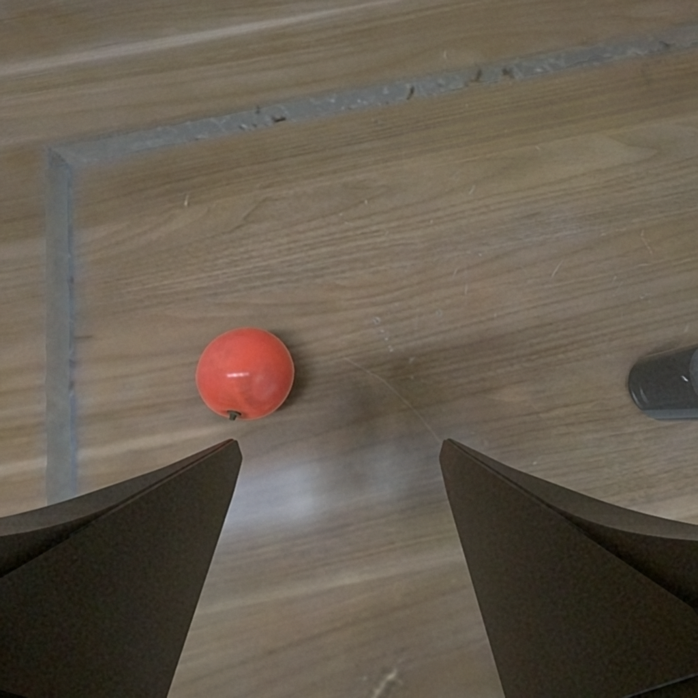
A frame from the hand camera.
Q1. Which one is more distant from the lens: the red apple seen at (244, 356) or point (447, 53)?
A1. Point (447, 53) lies farther out.

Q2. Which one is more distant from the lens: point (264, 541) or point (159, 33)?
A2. Point (159, 33) lies farther out.

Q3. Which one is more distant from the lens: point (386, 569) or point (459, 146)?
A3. Point (459, 146) lies farther out.

